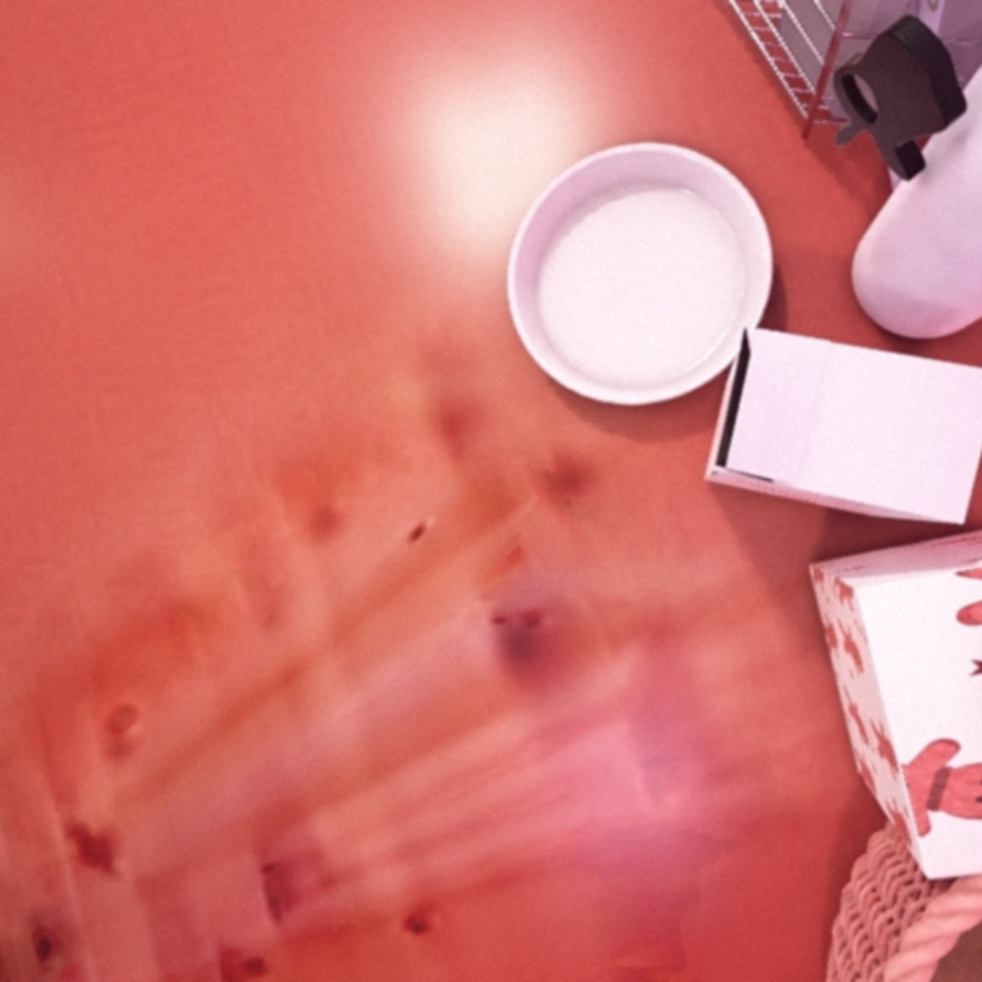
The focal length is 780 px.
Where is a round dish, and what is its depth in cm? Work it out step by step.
Position in the image: (666, 237)
Edges: (507, 273), (771, 273)
Size in pixels = 771 - 507 = 264 px
Physical size: about 13.9 cm
Depth = focal length * physical size / size in pixels = 780 * 13.9 / 264 = 41.1 cm
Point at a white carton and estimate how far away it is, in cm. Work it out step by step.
Position in the image: (813, 401)
Edges: (724, 398), (980, 453)
Size in pixels = sqrt((980 - 724)^2 + (453 - 398)^2) = 262 px
Physical size: about 9.1 cm
Depth = focal length * physical size / size in pixels = 780 * 9.1 / 262 = 27.1 cm
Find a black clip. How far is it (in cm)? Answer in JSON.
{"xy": [887, 80], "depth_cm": 25.5}
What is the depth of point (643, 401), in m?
0.41
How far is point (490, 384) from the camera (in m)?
0.47
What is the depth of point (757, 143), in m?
0.43
